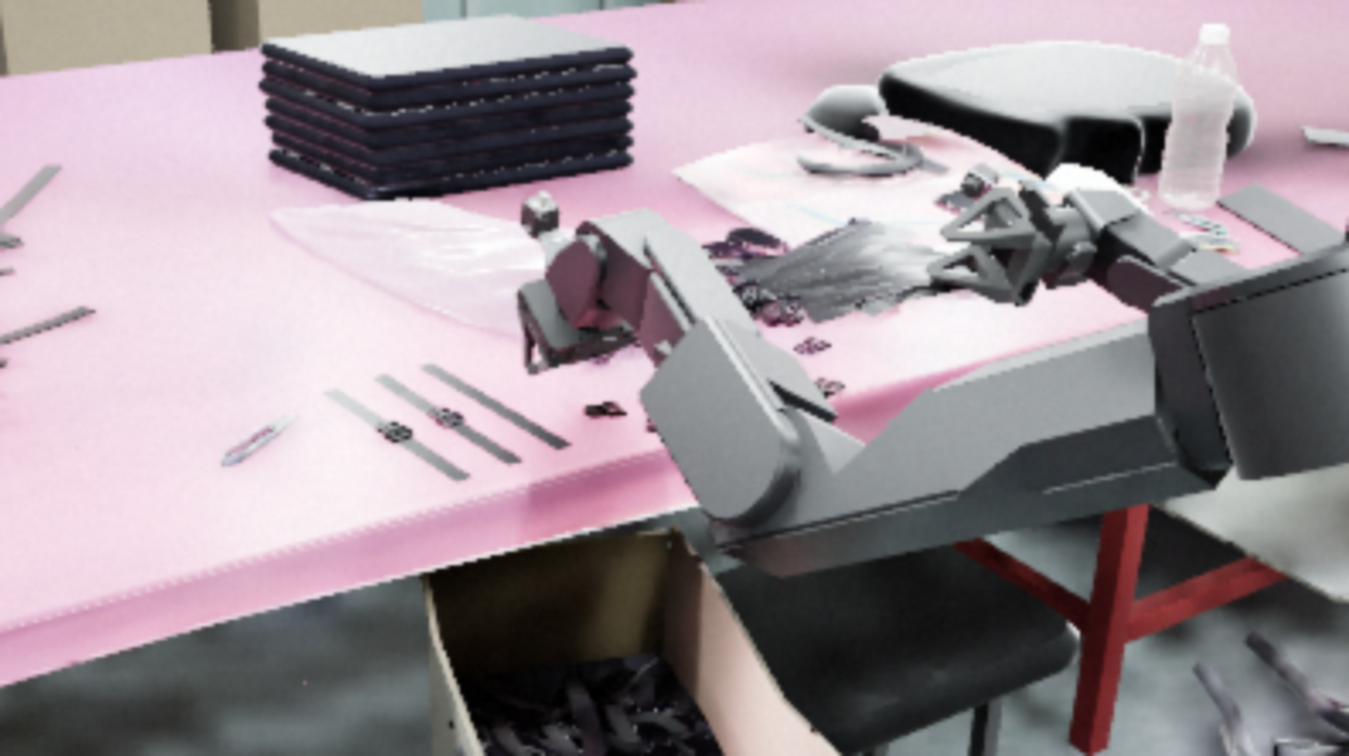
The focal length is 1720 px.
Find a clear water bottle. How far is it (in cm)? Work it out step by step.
Position in the image: (1204, 137)
Edges: (1185, 207), (1212, 44)
Apparent span = √((1212 − 1185)² + (207 − 44)²) = 165 px
True span ≈ 19.1 cm
Depth = focal length × true span / apparent span = 1720 × 19.1 / 165 = 199.1 cm
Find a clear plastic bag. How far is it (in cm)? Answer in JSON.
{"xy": [471, 270], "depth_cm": 172.0}
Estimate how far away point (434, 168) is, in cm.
200.9
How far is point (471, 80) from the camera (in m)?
1.988
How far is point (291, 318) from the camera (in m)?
1.679
